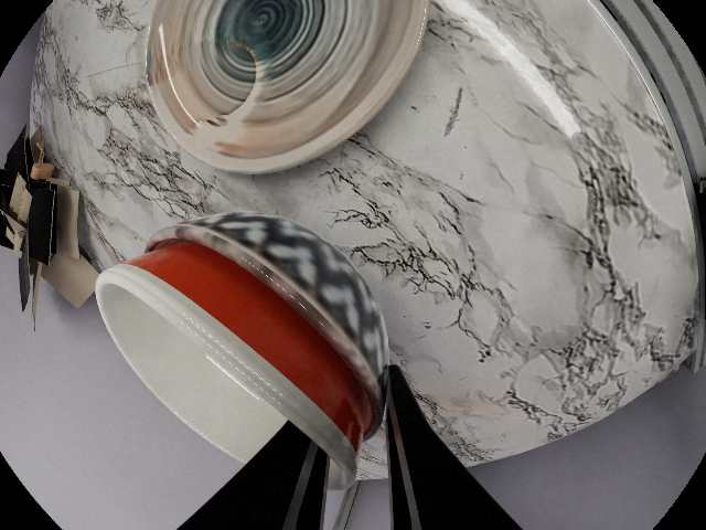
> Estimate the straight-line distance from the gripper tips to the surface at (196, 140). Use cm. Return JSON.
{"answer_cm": 17.5}
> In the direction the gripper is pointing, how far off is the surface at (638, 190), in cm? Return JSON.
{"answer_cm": 6.1}
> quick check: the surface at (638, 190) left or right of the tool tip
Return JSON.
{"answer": "right"}
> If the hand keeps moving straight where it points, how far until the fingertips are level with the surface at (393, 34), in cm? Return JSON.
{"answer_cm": 8.7}
